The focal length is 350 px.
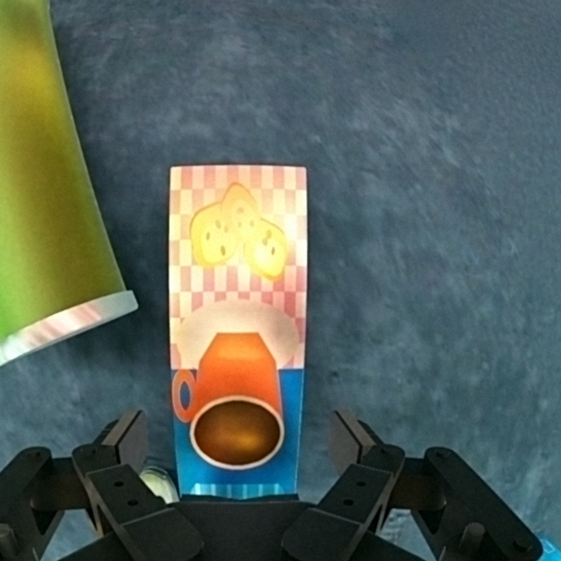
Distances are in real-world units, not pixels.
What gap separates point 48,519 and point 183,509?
2.03 inches

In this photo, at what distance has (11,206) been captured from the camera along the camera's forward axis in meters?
0.098

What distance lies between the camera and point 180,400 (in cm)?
12.6

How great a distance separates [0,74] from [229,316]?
0.485 feet

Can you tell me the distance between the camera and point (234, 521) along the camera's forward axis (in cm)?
6.5

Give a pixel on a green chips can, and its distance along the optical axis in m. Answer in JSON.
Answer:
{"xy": [66, 257], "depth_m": 0.109}

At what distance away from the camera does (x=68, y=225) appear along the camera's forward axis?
0.113 metres

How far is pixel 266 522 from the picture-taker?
0.065m

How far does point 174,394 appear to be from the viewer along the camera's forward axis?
126 mm

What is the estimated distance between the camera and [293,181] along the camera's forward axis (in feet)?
0.430

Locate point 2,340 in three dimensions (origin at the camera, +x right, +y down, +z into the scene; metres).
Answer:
(-0.099, 0.018, 0.094)

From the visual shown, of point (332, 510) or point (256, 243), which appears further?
point (256, 243)

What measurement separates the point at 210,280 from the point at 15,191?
0.083 m

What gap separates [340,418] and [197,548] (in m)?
0.094

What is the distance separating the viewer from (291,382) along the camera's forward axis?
13.1cm

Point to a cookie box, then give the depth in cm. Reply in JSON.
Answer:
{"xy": [224, 313], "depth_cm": 12.8}

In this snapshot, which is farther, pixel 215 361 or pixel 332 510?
pixel 215 361

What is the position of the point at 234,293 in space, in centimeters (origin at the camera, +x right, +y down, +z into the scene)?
(-1.7, 0.5, 12.8)
